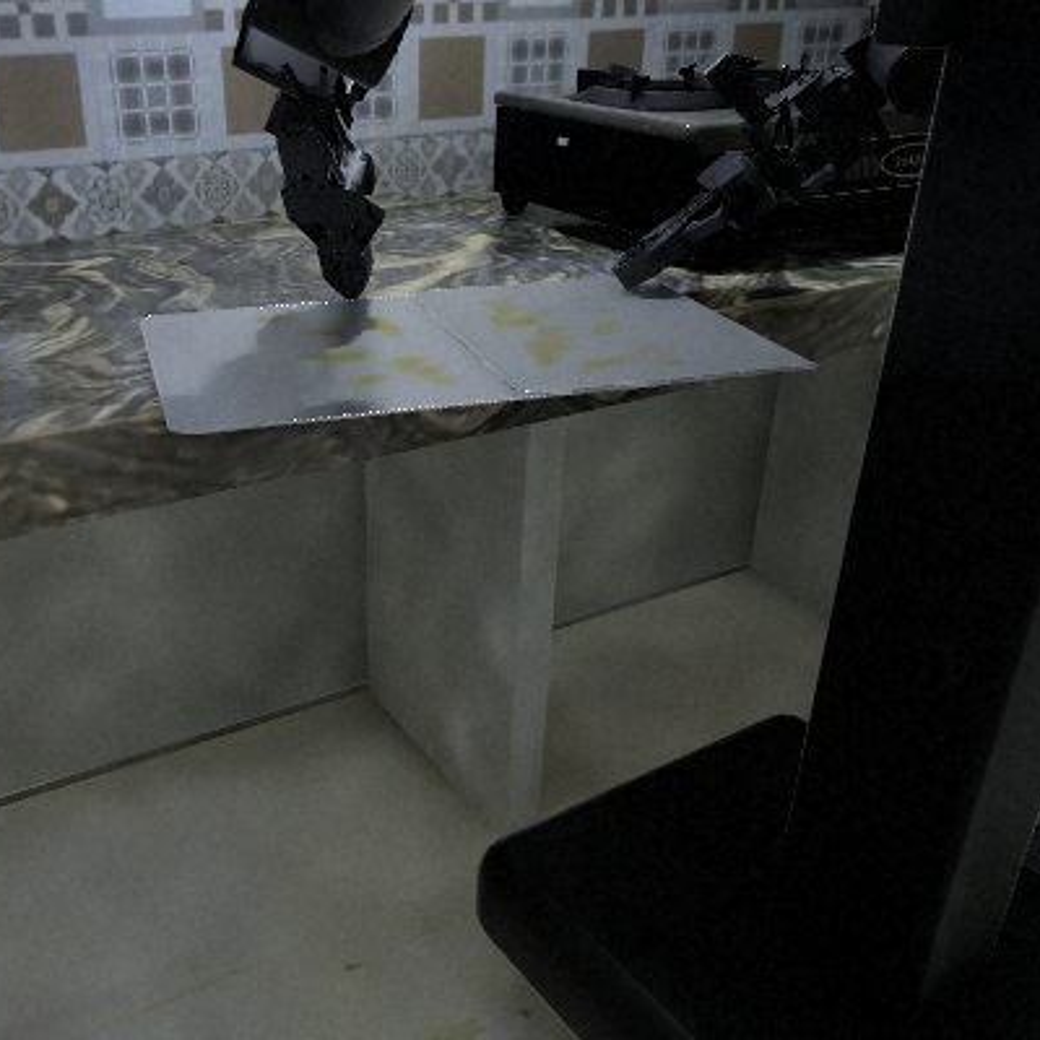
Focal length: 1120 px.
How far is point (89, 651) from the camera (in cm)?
175.5
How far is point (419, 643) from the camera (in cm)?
179.7
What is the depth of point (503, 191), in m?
1.581
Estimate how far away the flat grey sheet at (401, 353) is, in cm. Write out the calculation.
Physical span ≈ 56.5 cm
Opposite edges: (153, 376), (738, 323)
Span in pixels = √((738 - 153)² + (376 - 323)²) = 587 px
Distance from the camera = focal length × physical span / span in pixels = 1120 × 56.5 / 587 = 107.8 cm
